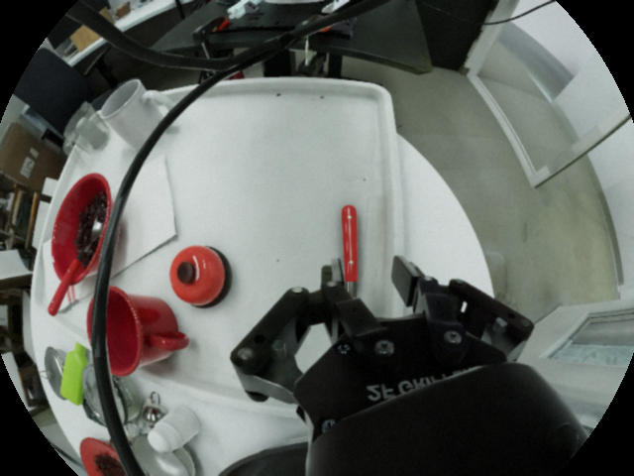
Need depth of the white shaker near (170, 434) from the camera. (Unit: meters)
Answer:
0.147 m
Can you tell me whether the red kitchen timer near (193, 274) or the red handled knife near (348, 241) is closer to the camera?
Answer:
the red kitchen timer
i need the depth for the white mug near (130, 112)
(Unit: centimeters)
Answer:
22.0 cm
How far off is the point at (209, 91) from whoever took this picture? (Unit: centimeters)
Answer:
31.0 cm
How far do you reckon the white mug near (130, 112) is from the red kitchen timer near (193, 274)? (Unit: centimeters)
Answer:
25.9 cm
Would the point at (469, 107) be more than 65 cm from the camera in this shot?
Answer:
yes
